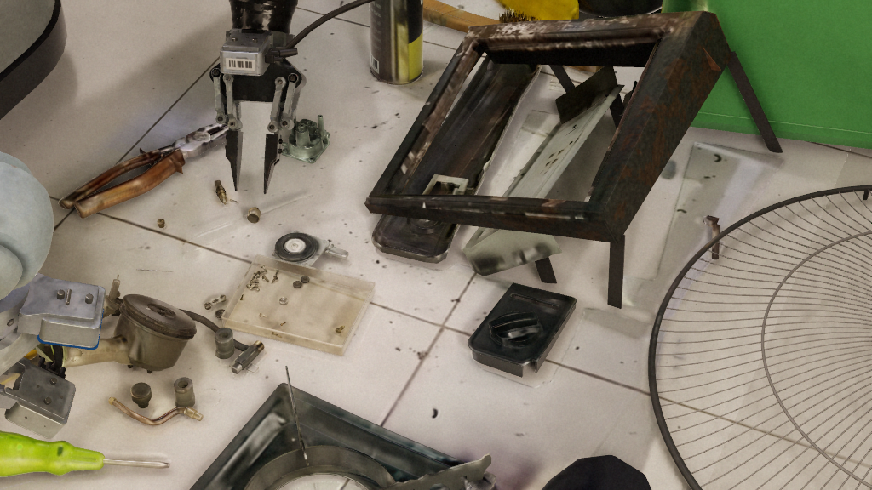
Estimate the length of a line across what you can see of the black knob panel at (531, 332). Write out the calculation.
Real size ≈ 6.9 cm
Edge pixels: (492, 309), (553, 346)
Size in pixels = sqrt((553 - 492)^2 + (346 - 309)^2) = 71 px
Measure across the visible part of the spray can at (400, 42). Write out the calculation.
Real size ≈ 5.9 cm
Edge pixels: (370, 42), (423, 42)
Size in pixels = 423 - 370 = 53 px
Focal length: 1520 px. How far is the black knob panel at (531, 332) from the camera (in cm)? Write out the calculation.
Depth = focal length * real size / size in pixels = 1520 * 6.9 / 71 = 147.7 cm
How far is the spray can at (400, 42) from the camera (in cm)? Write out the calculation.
Depth = focal length * real size / size in pixels = 1520 * 5.9 / 53 = 169.2 cm
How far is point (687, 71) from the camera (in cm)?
145.2
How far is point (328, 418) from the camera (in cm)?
132.8
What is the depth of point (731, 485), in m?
1.285
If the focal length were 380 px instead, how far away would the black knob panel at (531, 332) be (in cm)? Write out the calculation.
Depth = focal length * real size / size in pixels = 380 * 6.9 / 71 = 36.9 cm
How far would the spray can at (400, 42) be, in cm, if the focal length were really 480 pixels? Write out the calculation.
Depth = focal length * real size / size in pixels = 480 * 5.9 / 53 = 53.4 cm
